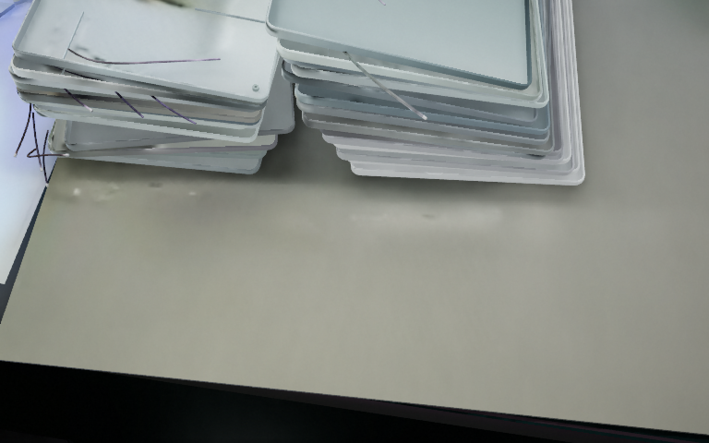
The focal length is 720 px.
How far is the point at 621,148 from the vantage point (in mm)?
581

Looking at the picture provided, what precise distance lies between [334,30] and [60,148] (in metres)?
0.26

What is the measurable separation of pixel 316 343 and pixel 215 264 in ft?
0.34

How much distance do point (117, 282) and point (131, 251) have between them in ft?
0.09

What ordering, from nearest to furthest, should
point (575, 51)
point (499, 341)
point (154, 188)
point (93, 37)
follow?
1. point (499, 341)
2. point (93, 37)
3. point (154, 188)
4. point (575, 51)

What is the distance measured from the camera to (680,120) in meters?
0.59

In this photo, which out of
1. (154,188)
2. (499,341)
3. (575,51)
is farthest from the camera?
(575,51)

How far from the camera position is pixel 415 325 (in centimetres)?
51.1

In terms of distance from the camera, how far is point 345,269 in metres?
0.54

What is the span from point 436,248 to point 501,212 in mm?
60

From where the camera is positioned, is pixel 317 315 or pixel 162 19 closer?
pixel 317 315

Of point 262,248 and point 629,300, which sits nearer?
point 629,300

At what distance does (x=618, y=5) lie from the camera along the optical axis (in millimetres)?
666

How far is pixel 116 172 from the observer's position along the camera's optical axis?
1.972ft

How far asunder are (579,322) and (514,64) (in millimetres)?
187

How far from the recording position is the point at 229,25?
565 millimetres

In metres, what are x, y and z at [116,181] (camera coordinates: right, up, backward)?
(-0.197, 0.033, -0.596)

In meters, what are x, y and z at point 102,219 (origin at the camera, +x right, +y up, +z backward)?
(-0.203, 0.002, -0.577)

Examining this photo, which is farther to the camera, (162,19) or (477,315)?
(162,19)

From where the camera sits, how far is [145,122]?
0.58m

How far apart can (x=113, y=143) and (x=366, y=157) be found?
0.667ft

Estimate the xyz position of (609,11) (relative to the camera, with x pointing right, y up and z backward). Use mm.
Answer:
(235, 194, -662)

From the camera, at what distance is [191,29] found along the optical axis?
557 millimetres
